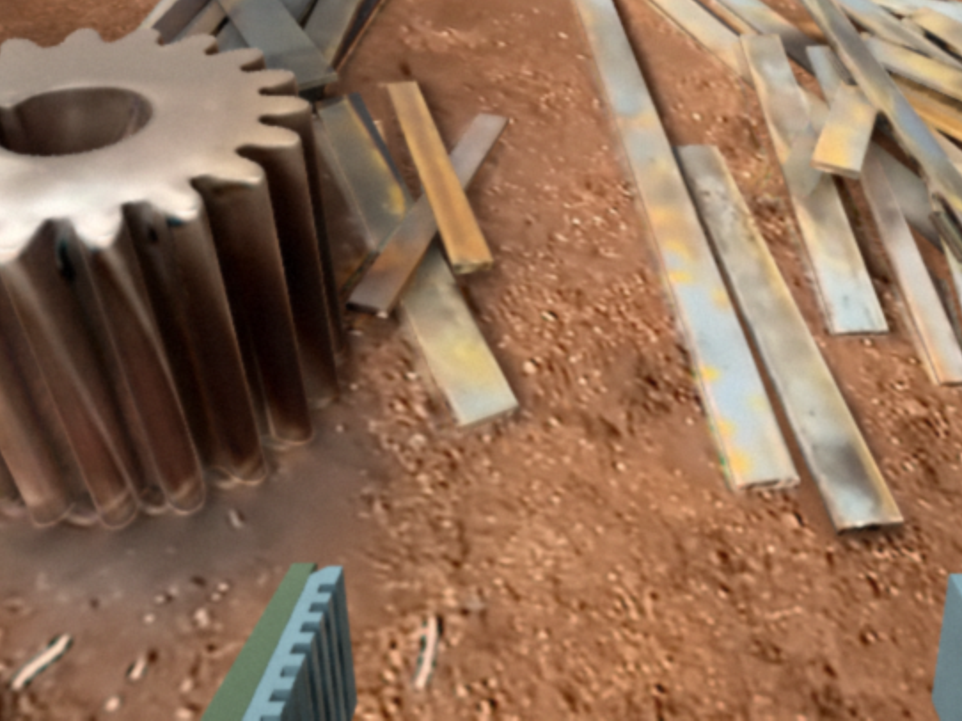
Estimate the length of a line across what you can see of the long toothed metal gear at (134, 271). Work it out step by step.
Real span ≈ 21.3 cm
Opposite edges: (134, 32), (134, 514)
Span in pixels = 514 − 32 = 482 px
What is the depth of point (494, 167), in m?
0.626
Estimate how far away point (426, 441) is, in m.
0.451
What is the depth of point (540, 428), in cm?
46.3
